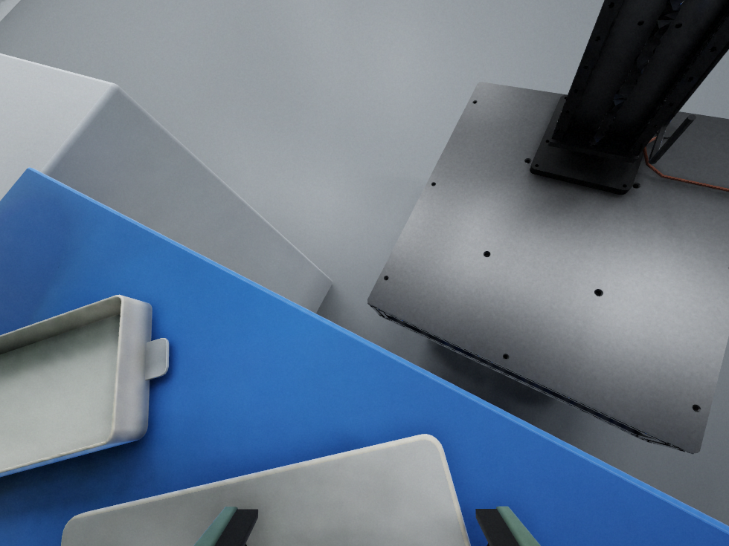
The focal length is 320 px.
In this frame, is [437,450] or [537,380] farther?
[537,380]

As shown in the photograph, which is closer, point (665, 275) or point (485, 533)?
point (485, 533)

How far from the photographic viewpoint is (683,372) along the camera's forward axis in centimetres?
47.0

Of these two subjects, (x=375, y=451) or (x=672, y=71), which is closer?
(x=375, y=451)

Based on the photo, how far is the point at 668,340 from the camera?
0.49m

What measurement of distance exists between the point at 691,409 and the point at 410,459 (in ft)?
1.87

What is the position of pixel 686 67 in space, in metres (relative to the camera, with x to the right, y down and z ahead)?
(0.411, -0.263, 0.406)

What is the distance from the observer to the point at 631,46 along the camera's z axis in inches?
17.12

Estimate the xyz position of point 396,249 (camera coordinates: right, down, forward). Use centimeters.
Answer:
(6.6, -4.7, 65.2)

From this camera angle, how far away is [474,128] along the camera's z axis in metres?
0.70

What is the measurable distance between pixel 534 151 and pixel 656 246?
0.27m

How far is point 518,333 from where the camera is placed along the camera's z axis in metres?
0.54

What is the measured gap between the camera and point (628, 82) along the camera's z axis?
0.45 metres

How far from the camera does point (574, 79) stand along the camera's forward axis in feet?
1.55

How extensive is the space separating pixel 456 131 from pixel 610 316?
1.549 feet

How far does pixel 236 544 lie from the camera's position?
0.321 feet

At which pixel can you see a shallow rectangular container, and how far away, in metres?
(71, 411), 0.216 metres

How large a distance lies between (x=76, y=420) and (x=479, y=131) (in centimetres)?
76.7
